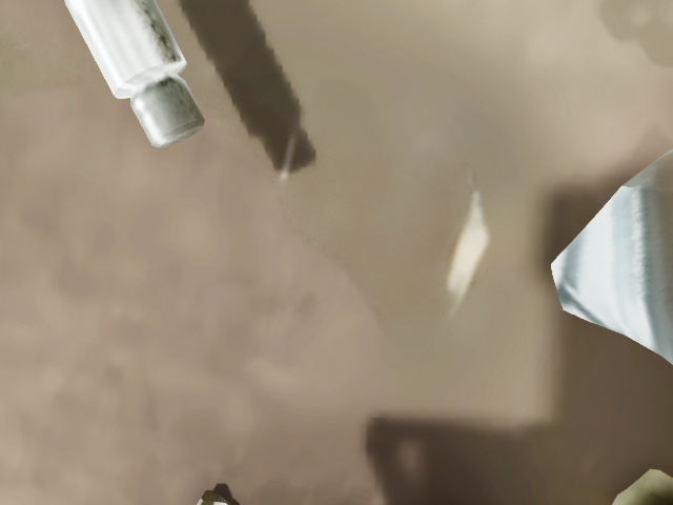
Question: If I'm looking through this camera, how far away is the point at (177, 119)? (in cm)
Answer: 10.9 cm.

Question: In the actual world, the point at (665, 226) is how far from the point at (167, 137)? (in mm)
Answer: ~104 mm

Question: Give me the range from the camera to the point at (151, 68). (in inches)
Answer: 4.2 in.

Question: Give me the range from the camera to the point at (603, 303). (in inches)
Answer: Roughly 4.9 in from the viewpoint.

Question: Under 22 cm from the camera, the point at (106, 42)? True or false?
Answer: True

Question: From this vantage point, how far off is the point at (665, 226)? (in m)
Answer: The point at (665, 226) sits about 0.117 m away.

